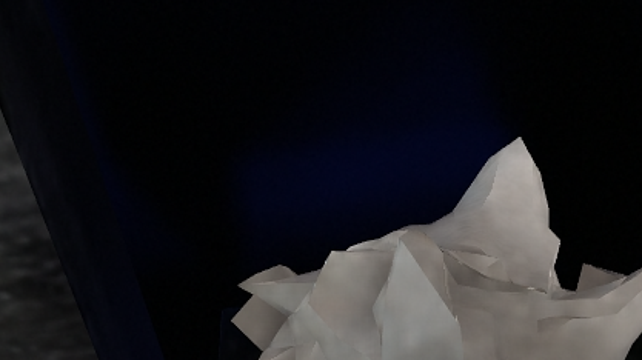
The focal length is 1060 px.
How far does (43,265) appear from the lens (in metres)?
0.197

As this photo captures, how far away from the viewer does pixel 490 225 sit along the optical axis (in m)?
0.148

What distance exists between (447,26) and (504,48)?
48 millimetres

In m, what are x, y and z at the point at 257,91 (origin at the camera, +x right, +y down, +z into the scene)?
(-0.039, -0.055, 0.665)

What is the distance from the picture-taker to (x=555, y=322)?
0.140 meters

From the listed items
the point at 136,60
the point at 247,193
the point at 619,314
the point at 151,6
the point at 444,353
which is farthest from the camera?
the point at 151,6

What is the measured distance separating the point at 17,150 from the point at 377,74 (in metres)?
0.489

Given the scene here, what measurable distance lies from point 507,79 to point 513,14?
0.256 feet

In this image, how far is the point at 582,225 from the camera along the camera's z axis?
0.517 meters

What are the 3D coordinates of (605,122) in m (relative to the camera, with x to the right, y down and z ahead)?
(0.153, -0.031, 0.582)

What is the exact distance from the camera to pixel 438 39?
0.682 m

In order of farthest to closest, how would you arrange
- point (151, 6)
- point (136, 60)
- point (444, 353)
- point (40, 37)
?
point (151, 6)
point (136, 60)
point (40, 37)
point (444, 353)

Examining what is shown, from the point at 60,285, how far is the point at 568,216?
36.6cm

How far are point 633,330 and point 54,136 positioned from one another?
4.48 inches

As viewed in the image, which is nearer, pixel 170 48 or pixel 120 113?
pixel 120 113

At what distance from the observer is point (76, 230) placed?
8.22 inches

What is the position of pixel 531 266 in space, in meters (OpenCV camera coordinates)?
(0.028, 0.012, 0.144)

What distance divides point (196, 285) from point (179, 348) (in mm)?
43

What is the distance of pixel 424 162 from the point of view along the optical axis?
0.578 meters

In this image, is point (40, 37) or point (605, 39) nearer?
point (40, 37)

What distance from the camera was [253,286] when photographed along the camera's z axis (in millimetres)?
142

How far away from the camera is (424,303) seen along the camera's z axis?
0.400ft

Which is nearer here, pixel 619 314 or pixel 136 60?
pixel 619 314
